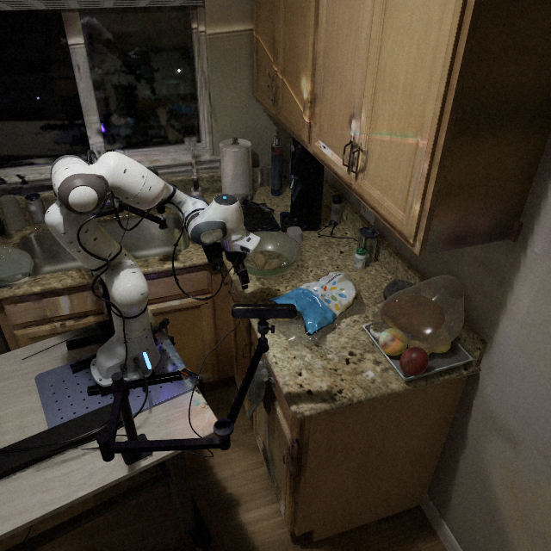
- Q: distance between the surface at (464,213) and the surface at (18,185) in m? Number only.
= 2.02
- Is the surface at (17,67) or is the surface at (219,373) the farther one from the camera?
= surface at (219,373)
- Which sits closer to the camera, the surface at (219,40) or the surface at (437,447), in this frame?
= surface at (437,447)
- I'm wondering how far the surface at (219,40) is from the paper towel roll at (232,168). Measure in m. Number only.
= 0.58
